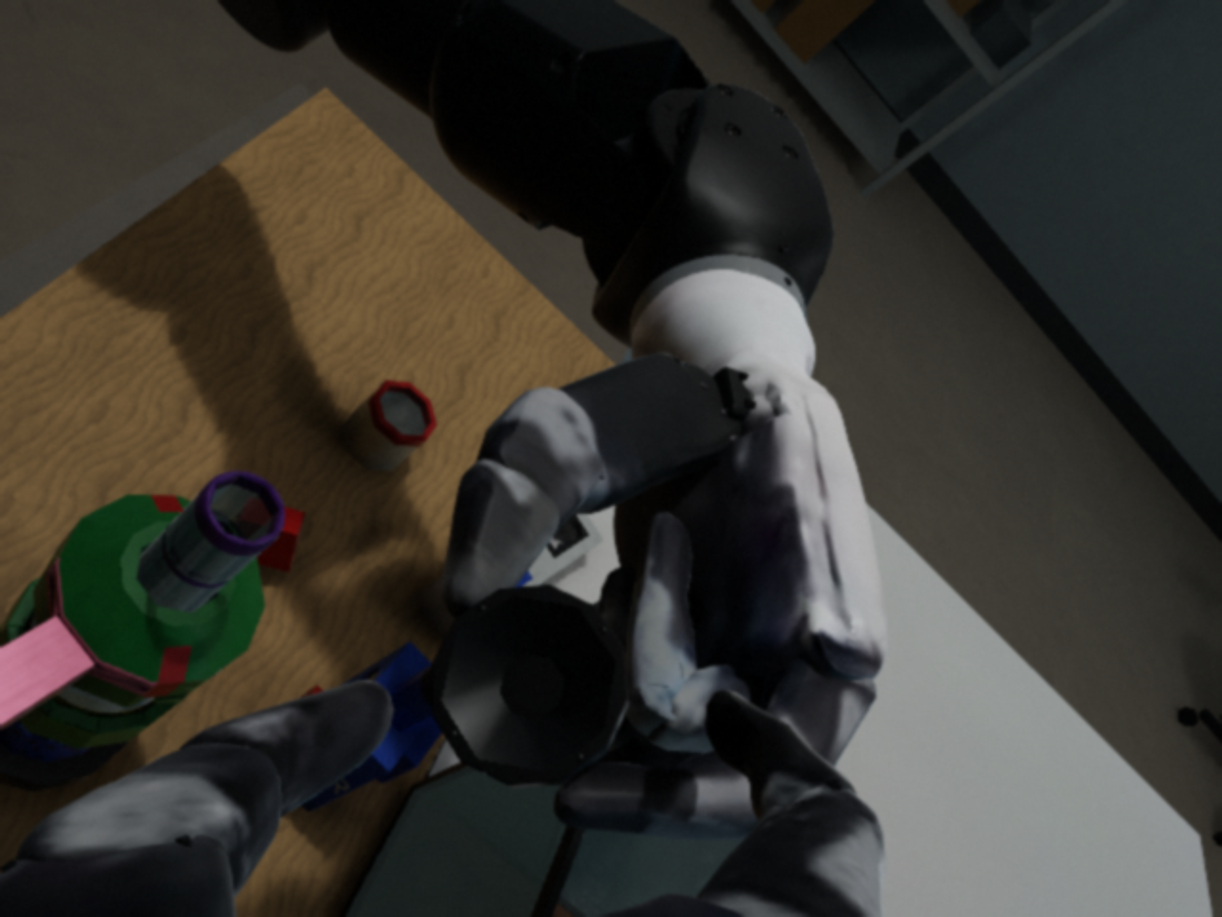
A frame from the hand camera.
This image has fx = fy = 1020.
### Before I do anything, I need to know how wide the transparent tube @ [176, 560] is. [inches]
Just about 0.9 inches.

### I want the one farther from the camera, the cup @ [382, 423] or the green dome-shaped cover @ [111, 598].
The cup is further away.

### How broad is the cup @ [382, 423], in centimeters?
It's about 5.0 centimeters across.

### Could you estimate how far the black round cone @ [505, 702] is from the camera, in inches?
Close to 7.2 inches.

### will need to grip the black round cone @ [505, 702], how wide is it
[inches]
The black round cone @ [505, 702]: about 1.4 inches.

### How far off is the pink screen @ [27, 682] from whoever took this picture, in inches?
The pink screen @ [27, 682] sits about 11.0 inches away.

